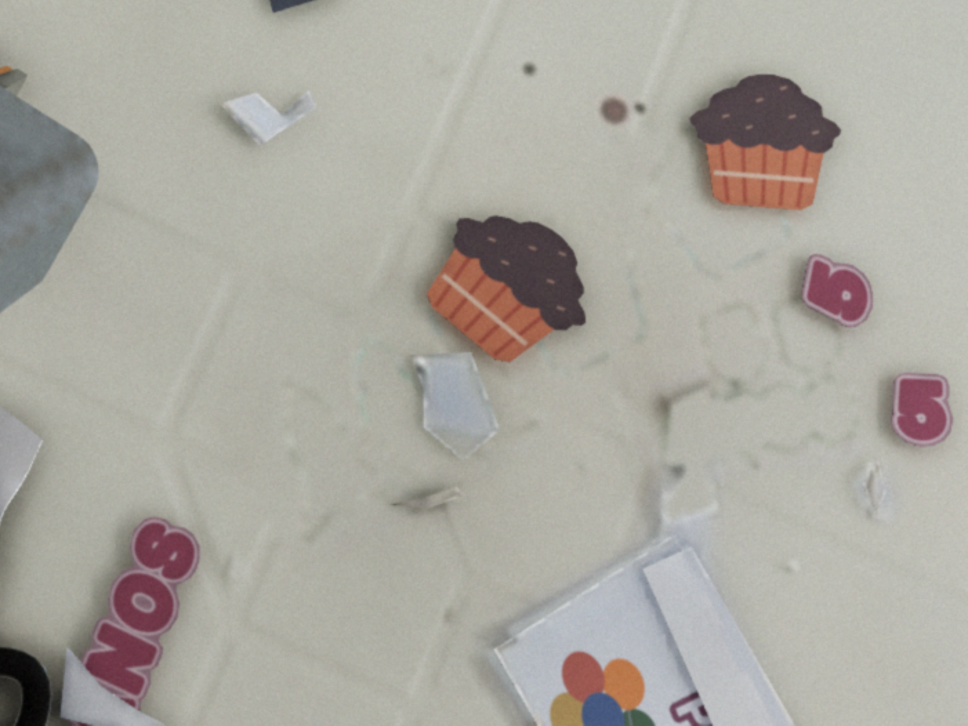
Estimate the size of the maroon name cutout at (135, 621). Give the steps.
True size ≈ 5.1 cm
Edges: (107, 691), (175, 526)
Size in the image = √((175 − 107)² + (691 − 526)²) = 178 px
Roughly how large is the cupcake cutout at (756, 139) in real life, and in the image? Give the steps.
True size ≈ 4.7 cm
Edges: (697, 135), (832, 146)
Size in the image = √((832 − 697)² + (146 − 135)²) = 135 px
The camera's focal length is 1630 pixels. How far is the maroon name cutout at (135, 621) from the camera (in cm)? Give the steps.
Depth = focal length × true size / size in the image = 1630 × 5.1 / 178 = 46.7 cm
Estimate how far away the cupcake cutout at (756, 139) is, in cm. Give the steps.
Depth = focal length × true size / size in the image = 1630 × 4.7 / 135 = 56.7 cm
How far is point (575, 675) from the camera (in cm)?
48.6
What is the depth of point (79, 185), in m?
0.397
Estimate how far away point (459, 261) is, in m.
0.515
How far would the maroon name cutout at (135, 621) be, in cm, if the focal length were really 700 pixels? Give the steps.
Depth = focal length × true size / size in the image = 700 × 5.1 / 178 = 20.1 cm
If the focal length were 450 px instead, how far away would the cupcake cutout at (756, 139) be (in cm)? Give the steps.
Depth = focal length × true size / size in the image = 450 × 4.7 / 135 = 15.7 cm
